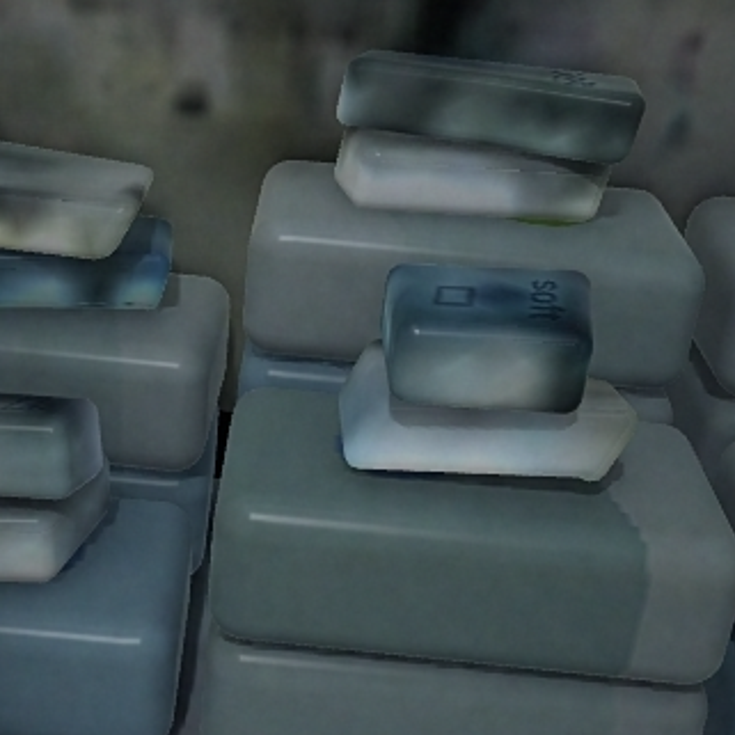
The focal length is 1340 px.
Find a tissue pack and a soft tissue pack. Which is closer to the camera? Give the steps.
Tissue pack: pixel (461, 166), depth ≈ 47.4 cm
Soft tissue pack: pixel (463, 314), depth ≈ 38.8 cm
Depths: 38.8 < 47.4
Answer: soft tissue pack
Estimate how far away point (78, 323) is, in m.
0.51
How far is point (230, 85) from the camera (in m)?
0.54
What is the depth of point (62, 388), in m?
0.50
